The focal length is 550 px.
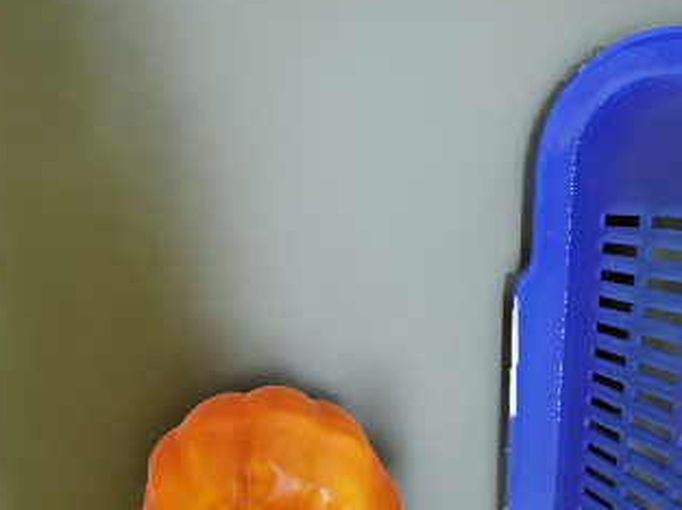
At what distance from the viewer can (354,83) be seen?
6.75 inches

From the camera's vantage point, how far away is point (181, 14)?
0.16m

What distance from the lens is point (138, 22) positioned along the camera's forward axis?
0.533 ft

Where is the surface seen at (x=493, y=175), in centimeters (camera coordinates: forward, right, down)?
(18.0, 4.6, -2.2)

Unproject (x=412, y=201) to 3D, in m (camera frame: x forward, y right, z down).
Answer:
(0.178, 0.021, -0.014)

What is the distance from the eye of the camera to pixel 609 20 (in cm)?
17.8

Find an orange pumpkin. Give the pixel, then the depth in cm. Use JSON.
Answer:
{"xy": [279, 467], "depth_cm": 14.2}

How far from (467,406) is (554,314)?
0.136ft

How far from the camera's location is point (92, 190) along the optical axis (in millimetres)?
166

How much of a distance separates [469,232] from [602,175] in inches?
1.53

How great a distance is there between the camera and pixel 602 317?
0.17 meters

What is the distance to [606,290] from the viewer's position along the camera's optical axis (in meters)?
0.17

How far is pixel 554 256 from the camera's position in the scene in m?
0.18
